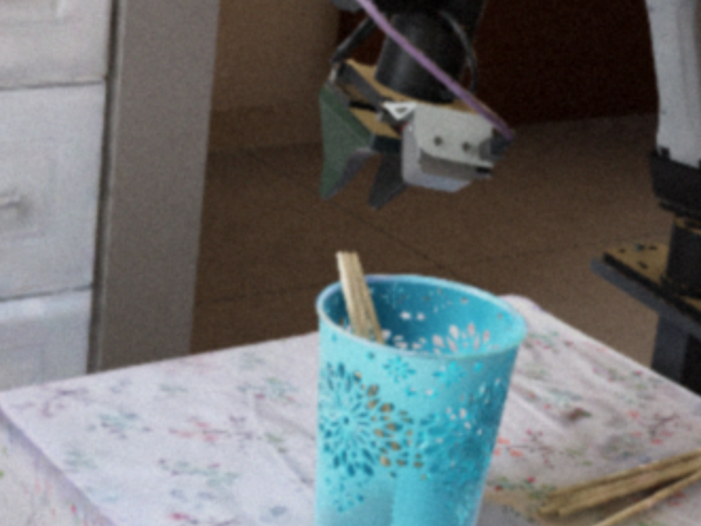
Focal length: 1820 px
Along the camera's viewing axis, the point at (554, 197) is 10.6 feet out.
Along the camera's viewing axis, the point at (600, 423) is 4.5 feet out.
Along the camera's viewing axis, the point at (24, 282) is 5.8 feet out.
Along the camera's viewing axis, the point at (123, 49) is 5.7 feet out.
Along the camera's viewing axis, the point at (680, 9) is 4.6 feet out.
Along the camera's viewing axis, the point at (235, 442) is 4.2 feet out.
The camera sees the point at (395, 516) at a depth of 3.6 feet.
The real-world distance between the point at (600, 423) and the point at (554, 197) is approximately 6.3 feet.
